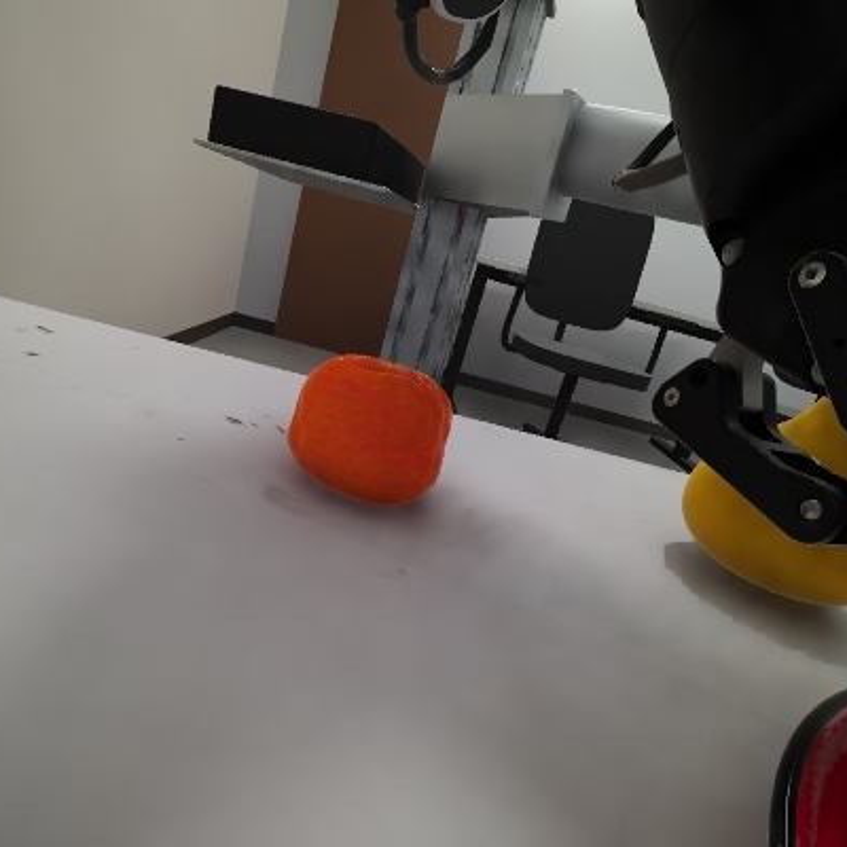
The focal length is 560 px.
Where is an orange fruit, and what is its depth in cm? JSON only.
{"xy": [394, 422], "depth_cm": 19.1}
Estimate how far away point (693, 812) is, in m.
0.113
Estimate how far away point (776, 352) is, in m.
0.142
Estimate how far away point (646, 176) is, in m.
0.201
